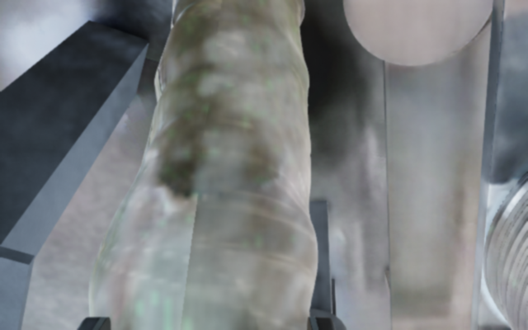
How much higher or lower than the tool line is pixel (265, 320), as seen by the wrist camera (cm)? 0.2 up
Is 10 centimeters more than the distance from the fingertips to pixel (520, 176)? no
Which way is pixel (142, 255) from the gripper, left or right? left
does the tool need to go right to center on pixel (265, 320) yes
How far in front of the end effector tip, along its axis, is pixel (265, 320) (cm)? 1.1
